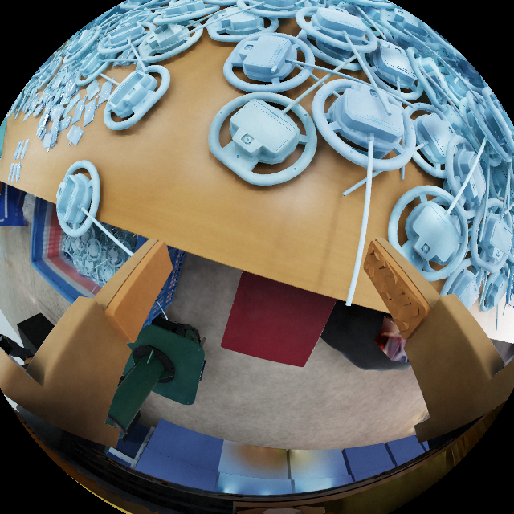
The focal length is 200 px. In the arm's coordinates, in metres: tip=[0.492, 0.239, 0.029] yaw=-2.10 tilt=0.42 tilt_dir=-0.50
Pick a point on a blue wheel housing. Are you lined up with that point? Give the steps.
Blue wheel housing: pixel (76, 197)
Where the gripper would land: (265, 235)
Error right in the image ~ -0.230 m
Error up in the image ~ 0.058 m
Image right, in the arm's axes = (cos(yaw), sin(yaw)) = (cos(-2.10), sin(-2.10)) = (-0.505, -0.863)
Image up, in the arm's axes = (-sin(yaw), cos(yaw)) = (0.863, -0.505)
Move = error right * image right + error up * image up = -0.230 * (-0.505, -0.863) + 0.058 * (0.863, -0.505) = (0.166, 0.169) m
New position = tip + move = (0.492, 0.239) + (0.166, 0.169) = (0.658, 0.408) m
Length of the move = sqrt(0.166**2 + 0.169**2) = 0.237 m
Lined up (within 0.02 m)? 0.237 >= 0.02, so no
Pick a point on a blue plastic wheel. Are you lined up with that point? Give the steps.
Blue plastic wheel: pixel (424, 222)
Where the gripper would land: (265, 235)
Error right in the image ~ 0.159 m
Error up in the image ~ 0.020 m
Image right, in the arm's axes = (cos(yaw), sin(yaw)) = (cos(-2.10), sin(-2.10)) = (-0.505, -0.863)
Image up, in the arm's axes = (-sin(yaw), cos(yaw)) = (0.863, -0.505)
Move = error right * image right + error up * image up = 0.159 * (-0.505, -0.863) + 0.020 * (0.863, -0.505) = (-0.063, -0.147) m
New position = tip + move = (0.492, 0.239) + (-0.063, -0.147) = (0.429, 0.092) m
Length of the move = sqrt((-0.063)**2 + (-0.147)**2) = 0.160 m
Lined up (within 0.02 m)? 0.160 >= 0.02, so no
